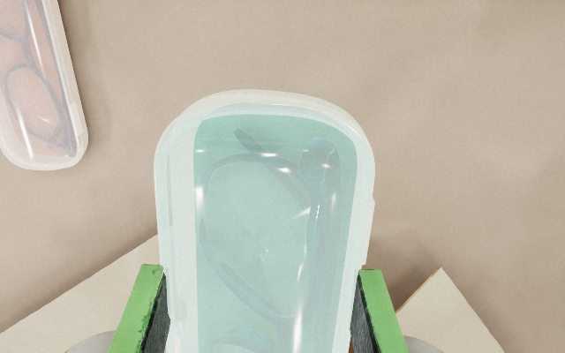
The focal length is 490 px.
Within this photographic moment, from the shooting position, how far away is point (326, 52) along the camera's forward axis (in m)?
0.300

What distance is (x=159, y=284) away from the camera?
0.455ft

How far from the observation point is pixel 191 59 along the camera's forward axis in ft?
1.036

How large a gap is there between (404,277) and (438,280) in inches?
2.15

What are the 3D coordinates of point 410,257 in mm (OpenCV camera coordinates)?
(94, 60, 363)

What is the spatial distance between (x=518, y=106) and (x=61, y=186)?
1.080ft

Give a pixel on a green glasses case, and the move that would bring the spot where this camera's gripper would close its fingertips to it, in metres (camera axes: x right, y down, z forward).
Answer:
(277, 281), offset (0.006, -0.007, -0.026)

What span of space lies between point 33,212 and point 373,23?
0.302 m

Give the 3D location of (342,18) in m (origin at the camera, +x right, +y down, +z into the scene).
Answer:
(0.036, -0.093, 0.289)

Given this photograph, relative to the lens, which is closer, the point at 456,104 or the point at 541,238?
the point at 456,104

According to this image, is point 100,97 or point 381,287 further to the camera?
point 100,97

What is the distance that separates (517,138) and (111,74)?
26.6cm

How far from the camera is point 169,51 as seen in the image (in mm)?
315

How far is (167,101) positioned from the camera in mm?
333

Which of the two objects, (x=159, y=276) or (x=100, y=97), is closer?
(x=159, y=276)

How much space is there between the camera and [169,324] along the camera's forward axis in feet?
0.502

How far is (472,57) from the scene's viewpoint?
289mm

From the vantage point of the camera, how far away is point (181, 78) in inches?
12.73
